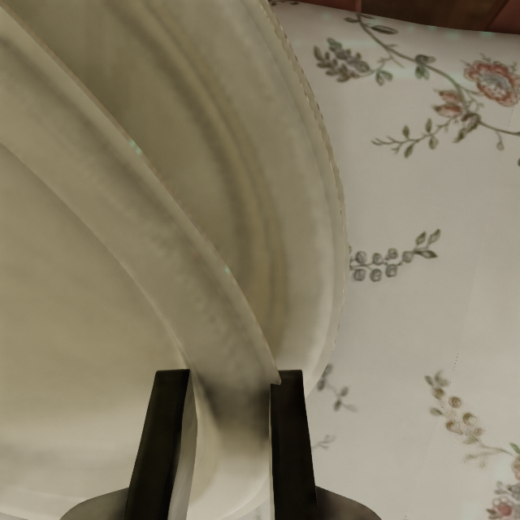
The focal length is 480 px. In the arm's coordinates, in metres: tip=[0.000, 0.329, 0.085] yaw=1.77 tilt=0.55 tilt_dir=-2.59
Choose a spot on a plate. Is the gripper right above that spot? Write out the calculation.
Plate: pixel (283, 41)
Going straight down, the gripper lands at: (270, 336)
Gap right in the picture ≈ 0.010 m
Gap up in the picture ≈ 0.075 m
Picture right, in the arm's axes = (cos(yaw), sin(yaw)) = (cos(1.77), sin(1.77)) = (-0.198, 0.980)
Picture up, in the arm's axes = (-sin(yaw), cos(yaw)) = (-0.980, -0.198)
Move = gap right × picture right + gap up × picture up = 0.010 × (-0.198, 0.980) + 0.075 × (-0.980, -0.198) = (-0.075, -0.005) m
Target = tip + move = (0.000, 0.329) + (-0.075, -0.005) = (-0.075, 0.324) m
Distance to move = √((-0.075)² + (-0.005)²) = 0.075 m
Lined up (within 0.02 m)? 0.075 ≥ 0.02, so no
